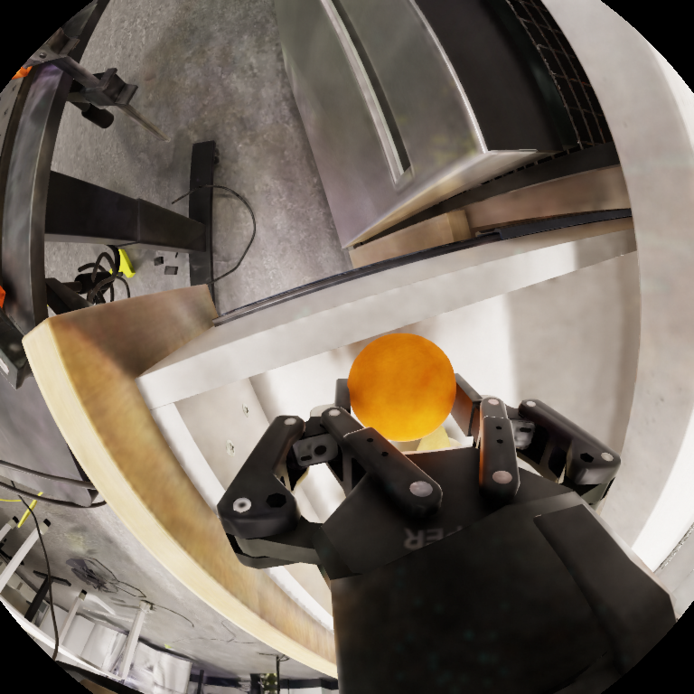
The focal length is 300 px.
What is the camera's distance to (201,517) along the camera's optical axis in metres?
0.10

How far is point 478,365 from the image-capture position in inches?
8.25

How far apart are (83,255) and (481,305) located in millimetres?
1201

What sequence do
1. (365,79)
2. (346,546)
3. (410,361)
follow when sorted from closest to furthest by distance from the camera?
(346,546), (410,361), (365,79)

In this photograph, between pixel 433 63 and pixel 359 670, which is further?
pixel 433 63

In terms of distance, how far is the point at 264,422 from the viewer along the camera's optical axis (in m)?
0.19

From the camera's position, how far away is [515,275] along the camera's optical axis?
0.10 meters

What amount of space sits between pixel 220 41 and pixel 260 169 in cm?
62.6

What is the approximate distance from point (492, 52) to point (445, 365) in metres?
0.15

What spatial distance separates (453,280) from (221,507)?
0.330 feet

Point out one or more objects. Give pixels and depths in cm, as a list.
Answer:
- orange toy (420, 375): 13.1 cm
- dishwasher (409, 65): 9.0 cm

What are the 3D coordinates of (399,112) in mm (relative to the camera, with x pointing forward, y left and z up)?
(125, -29, 129)

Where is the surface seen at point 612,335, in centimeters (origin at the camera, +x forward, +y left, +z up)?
(22.7, -28.4, 1.2)

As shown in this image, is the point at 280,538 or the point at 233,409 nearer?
the point at 280,538

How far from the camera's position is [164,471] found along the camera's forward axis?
8.8 centimetres

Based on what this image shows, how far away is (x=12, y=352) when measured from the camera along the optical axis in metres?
0.10

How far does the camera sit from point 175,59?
57.4 cm

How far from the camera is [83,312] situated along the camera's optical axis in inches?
2.67
